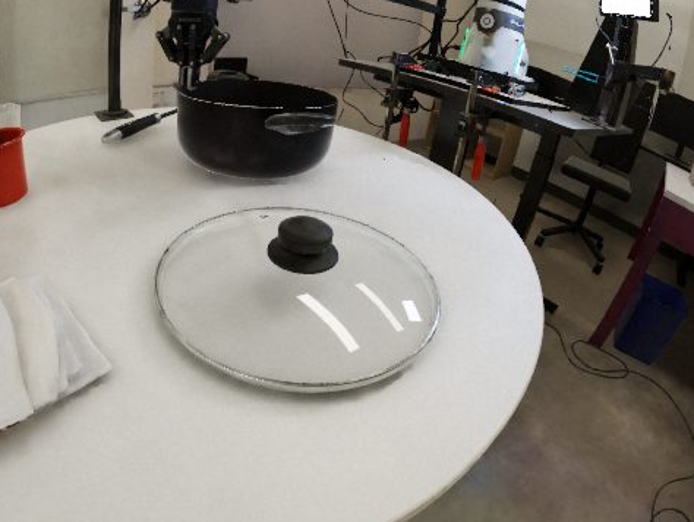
The glass pot lid @ (302, 277) — depth? Reply in plain English.
From the lens, the glass pot lid @ (302, 277) is about 11.8 inches away.
What's the distance from my viewpoint to the black cooking pot @ (261, 129)? Reply in plain English.
The distance between the lens and the black cooking pot @ (261, 129) is 17.9 inches.
What is the depth value of the spot at pixel (73, 415)? Reply in plain English.
Seen from the camera, the spot at pixel (73, 415) lies at a depth of 7.3 inches.
Which sits further from the lens, the spot at pixel (30, 239) or the spot at pixel (337, 471)? Reply in plain English.
In this photo, of the spot at pixel (337, 471) and the spot at pixel (30, 239), the more distant one is the spot at pixel (30, 239).
Does the spot at pixel (508, 345) fall at a range of less than 20 inches from the camera? Write 1 for yes and 0 for no.
1
